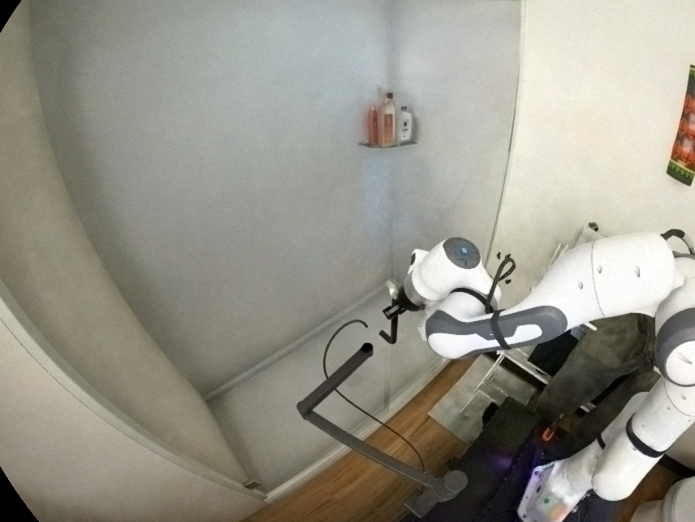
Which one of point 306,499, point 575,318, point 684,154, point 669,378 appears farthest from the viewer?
point 306,499

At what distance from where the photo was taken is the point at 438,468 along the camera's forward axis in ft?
4.027

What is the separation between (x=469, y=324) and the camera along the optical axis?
0.417 metres

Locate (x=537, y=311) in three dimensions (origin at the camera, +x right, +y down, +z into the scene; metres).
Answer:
(0.247, 0.068, 0.327)

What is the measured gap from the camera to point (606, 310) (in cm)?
26.9

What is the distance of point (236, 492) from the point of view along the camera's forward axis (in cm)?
86.7

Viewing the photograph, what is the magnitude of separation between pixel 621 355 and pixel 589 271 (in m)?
0.594

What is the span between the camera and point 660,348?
0.184 metres

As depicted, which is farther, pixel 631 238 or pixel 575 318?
pixel 575 318

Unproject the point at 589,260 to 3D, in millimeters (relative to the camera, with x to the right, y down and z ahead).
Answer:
(308, 3, 286)

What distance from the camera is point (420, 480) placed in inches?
14.40

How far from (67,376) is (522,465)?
1105mm

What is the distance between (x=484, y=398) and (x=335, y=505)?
1039 mm

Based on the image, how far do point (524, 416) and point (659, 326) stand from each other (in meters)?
0.707

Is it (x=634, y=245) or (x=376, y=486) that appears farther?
(x=376, y=486)

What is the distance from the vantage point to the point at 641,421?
0.833 feet

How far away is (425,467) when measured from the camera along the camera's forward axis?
124.2 cm
